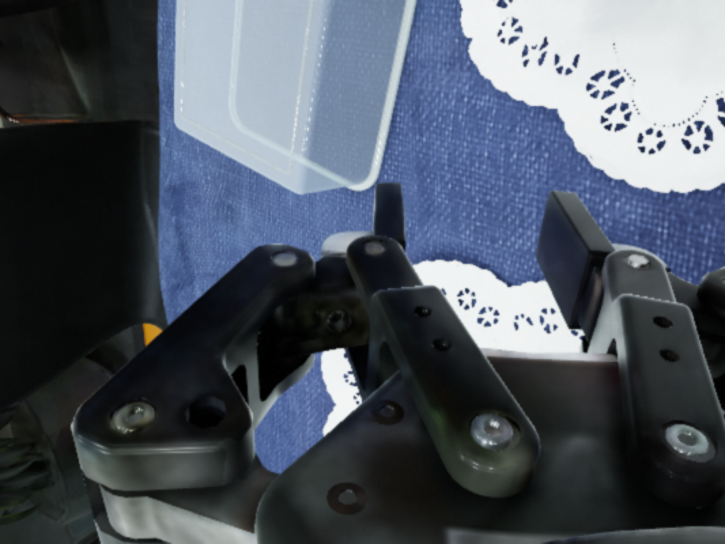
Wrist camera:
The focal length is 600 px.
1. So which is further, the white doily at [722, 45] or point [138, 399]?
the white doily at [722, 45]
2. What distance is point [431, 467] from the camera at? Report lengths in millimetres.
81 mm or so.
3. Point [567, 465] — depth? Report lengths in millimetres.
It's 81 mm away.
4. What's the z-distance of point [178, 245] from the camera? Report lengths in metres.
0.503 m.
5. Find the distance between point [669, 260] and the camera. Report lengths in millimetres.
268 mm from the camera.
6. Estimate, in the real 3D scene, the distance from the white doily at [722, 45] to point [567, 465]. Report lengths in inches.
Looks like 8.5 in.
